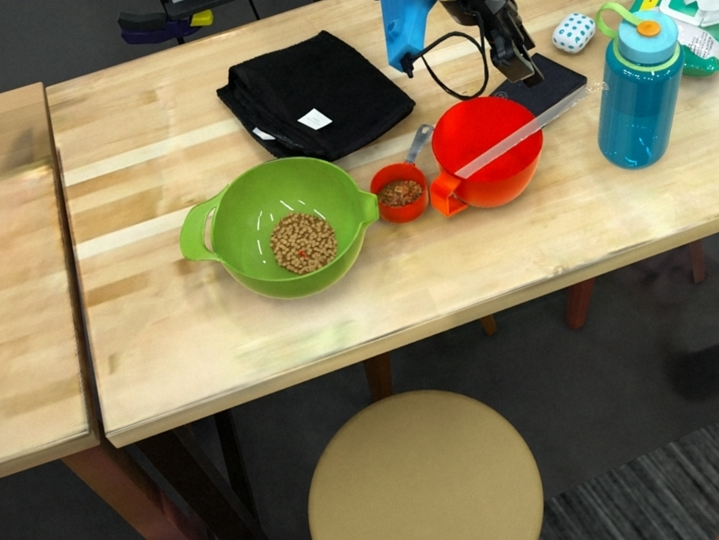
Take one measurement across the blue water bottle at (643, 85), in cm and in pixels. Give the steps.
Physical span ≈ 8.2 cm
Opposite edges: (608, 86), (679, 85)
Span in pixels = √((679 − 608)² + (86 − 85)²) = 71 px
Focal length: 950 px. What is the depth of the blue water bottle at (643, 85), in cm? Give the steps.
Depth = focal length × physical span / span in pixels = 950 × 8.2 / 71 = 109.7 cm
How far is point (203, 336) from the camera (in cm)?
117.1
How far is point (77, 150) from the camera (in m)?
1.365
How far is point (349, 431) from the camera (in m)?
1.426
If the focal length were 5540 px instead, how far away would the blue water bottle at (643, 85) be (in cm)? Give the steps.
Depth = focal length × physical span / span in pixels = 5540 × 8.2 / 71 = 639.8 cm
